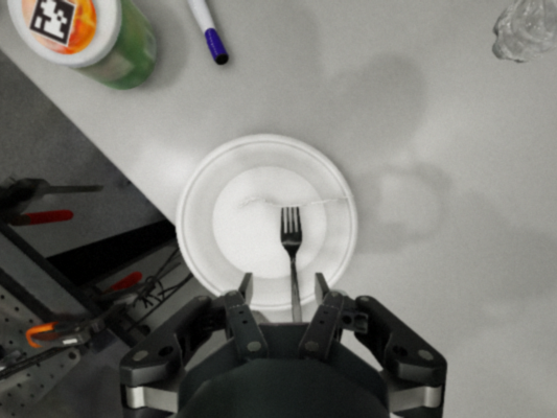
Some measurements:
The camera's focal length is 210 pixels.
1. Taking depth into account, what's the distance between the green tub near <108, 63> and the black fork near <292, 240>?
10.7in.
2. the camera and the thick white marker near <198, 12> more than 5.2in apart? Reply YES or NO.
YES.
3. Give the depth of point <170, 351> relative to the camera.
3.8in.
